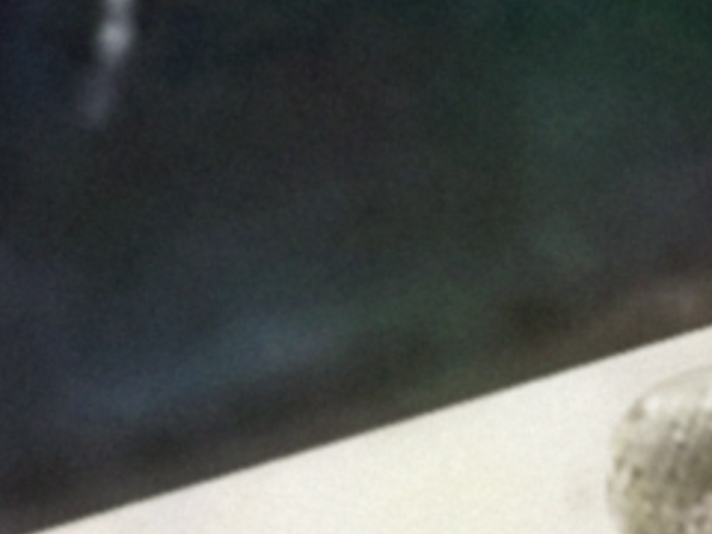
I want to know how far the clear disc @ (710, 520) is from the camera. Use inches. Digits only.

6

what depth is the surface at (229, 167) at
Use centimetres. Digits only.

16

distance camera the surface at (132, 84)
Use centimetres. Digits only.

16

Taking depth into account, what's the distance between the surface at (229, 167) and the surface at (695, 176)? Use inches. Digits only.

1

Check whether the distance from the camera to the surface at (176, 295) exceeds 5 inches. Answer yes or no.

Yes.

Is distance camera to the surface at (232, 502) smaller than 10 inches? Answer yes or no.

Yes.

